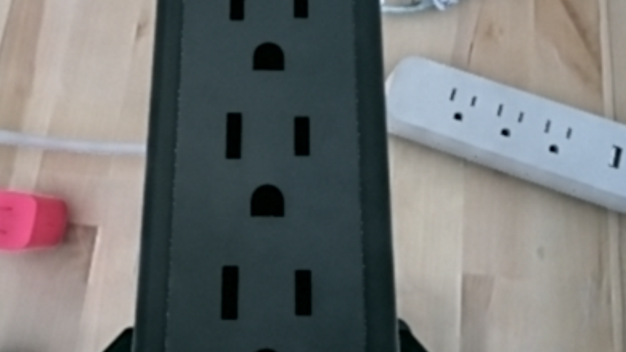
How far left or right of the fingertips is the white power strip seen at (585, 166)?
Right: 18.2 centimetres
Relative to the gripper, how far over to the left or right is the pink usb charger plug seen at (10, 232)?
Left: 14.4 centimetres
